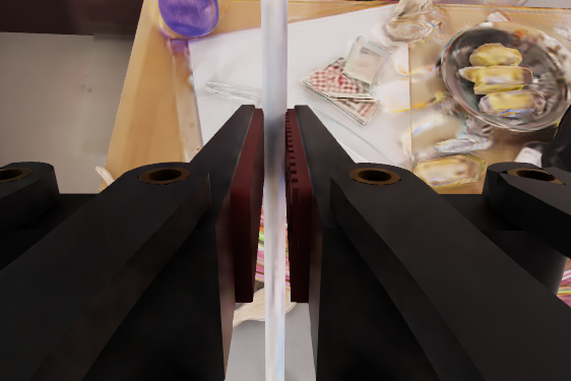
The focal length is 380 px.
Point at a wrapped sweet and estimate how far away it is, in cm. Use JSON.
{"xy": [492, 52], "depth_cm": 43.6}
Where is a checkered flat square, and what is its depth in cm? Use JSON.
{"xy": [334, 77], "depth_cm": 43.2}
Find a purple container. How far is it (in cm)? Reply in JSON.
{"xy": [179, 12], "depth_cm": 43.3}
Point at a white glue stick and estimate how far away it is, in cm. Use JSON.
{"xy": [273, 299], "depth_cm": 13.8}
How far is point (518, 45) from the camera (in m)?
0.454
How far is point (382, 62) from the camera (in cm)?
44.5
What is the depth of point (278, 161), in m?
0.120
